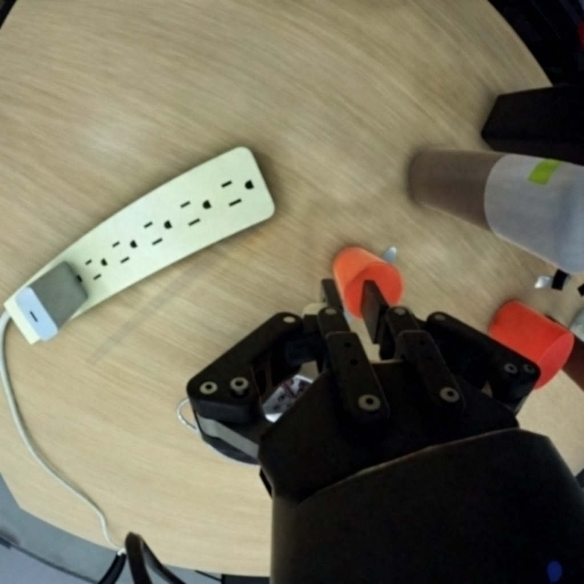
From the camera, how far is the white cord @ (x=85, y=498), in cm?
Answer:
36.5 centimeters
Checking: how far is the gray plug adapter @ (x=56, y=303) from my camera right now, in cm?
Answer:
14.8 centimeters
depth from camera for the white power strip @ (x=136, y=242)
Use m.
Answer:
0.174 meters
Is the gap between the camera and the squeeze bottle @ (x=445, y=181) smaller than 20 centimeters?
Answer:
yes
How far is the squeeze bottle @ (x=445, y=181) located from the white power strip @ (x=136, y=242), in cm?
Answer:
20.1 centimeters
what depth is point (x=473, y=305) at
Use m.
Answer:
0.259 meters
